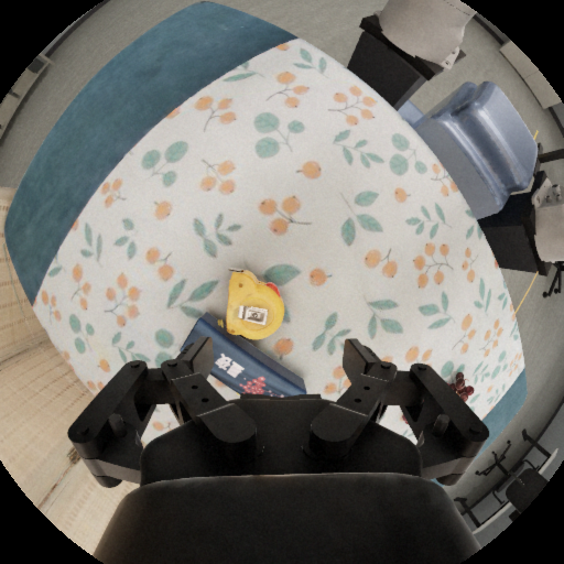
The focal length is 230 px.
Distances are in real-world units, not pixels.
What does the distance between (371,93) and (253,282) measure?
329mm

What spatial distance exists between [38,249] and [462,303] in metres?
0.77

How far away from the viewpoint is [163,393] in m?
0.09

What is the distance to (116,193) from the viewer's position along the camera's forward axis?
255 millimetres

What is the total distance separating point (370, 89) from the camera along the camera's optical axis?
0.800 ft

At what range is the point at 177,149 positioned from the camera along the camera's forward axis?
0.829ft

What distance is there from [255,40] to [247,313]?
434mm

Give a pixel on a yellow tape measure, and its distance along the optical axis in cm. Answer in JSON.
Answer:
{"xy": [243, 317], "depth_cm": 24.8}

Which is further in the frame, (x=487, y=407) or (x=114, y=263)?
(x=487, y=407)

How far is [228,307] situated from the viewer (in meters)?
0.25

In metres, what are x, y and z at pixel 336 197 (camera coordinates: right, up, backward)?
(0.068, 0.105, -0.268)

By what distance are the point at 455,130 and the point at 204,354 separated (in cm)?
55.3

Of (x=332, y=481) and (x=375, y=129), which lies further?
(x=375, y=129)

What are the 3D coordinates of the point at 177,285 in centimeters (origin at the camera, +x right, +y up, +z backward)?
(-13.5, -0.5, -27.7)

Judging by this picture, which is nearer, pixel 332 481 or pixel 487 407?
pixel 332 481

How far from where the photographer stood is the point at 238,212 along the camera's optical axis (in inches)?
10.55

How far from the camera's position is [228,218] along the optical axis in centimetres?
26.9

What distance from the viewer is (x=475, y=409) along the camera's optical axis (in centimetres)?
33.7
